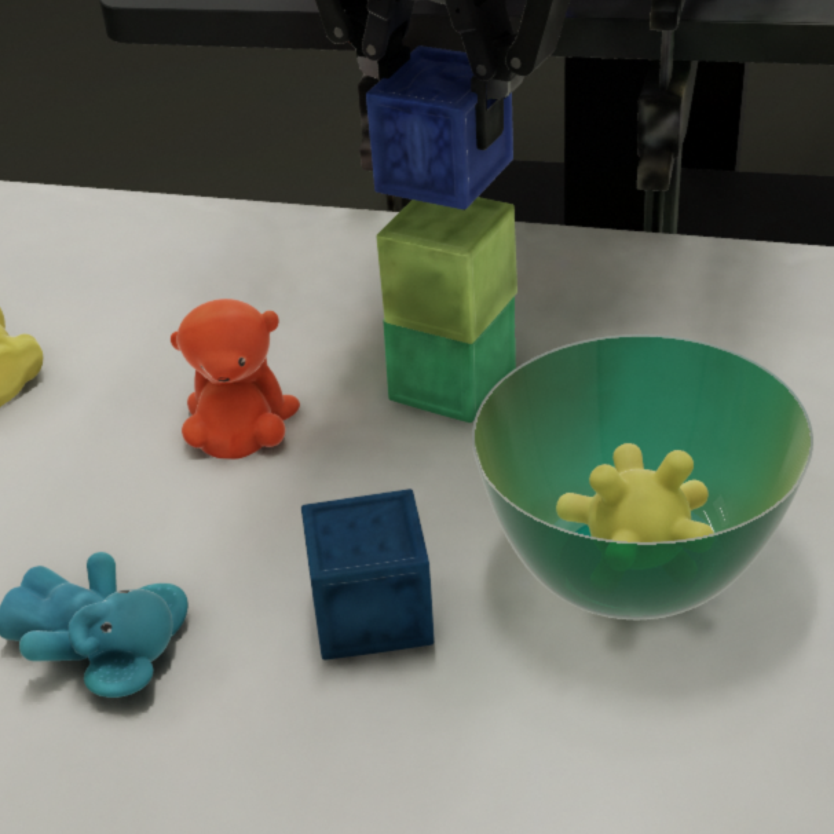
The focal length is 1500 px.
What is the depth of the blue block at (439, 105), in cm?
76.0
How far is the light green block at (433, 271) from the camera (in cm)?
83.3
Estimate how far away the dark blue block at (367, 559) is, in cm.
71.2
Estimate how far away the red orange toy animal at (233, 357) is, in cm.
82.1
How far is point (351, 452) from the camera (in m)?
0.829
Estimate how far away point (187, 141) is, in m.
2.417
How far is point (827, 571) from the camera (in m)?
0.721
